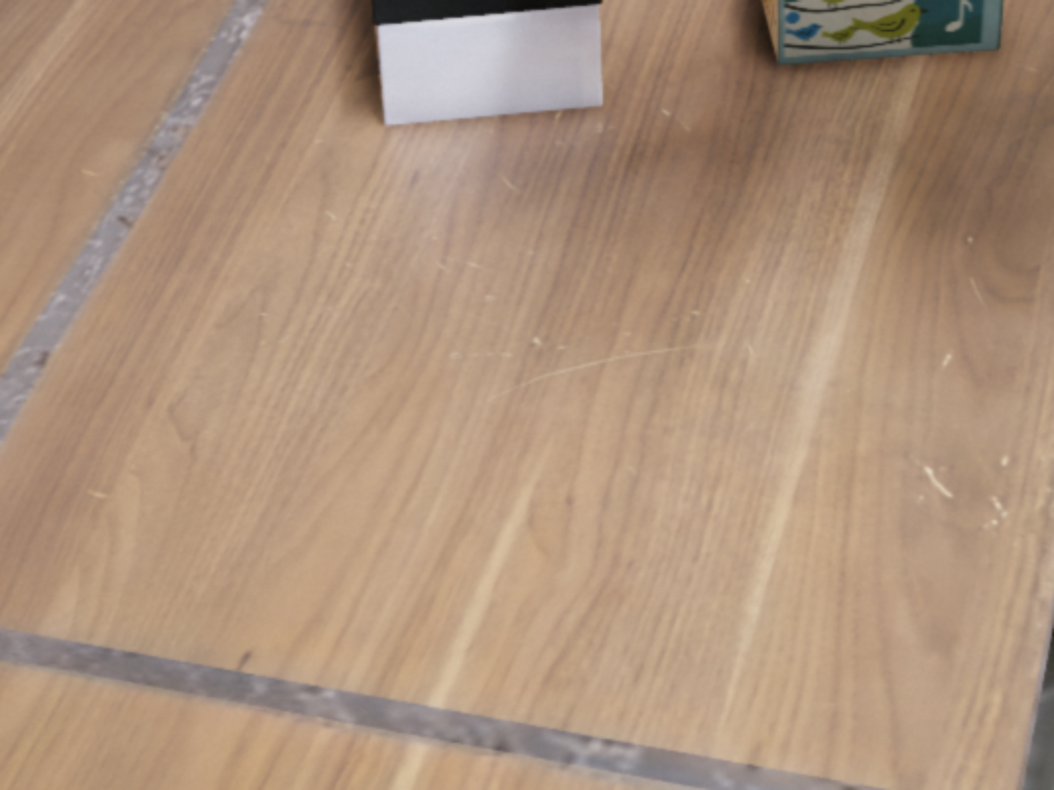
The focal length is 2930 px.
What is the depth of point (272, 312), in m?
1.374
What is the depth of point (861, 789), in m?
1.091
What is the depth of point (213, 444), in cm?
130.0
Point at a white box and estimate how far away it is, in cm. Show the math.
Pixel: (450, 81)
Opposite edges: (380, 76), (600, 55)
Size in the image = sqrt((600 - 380)^2 + (76 - 55)^2) = 221 px
Real size ≈ 11.0 cm
Depth = focal length * real size / size in the image = 2930 * 11.0 / 221 = 145.8 cm
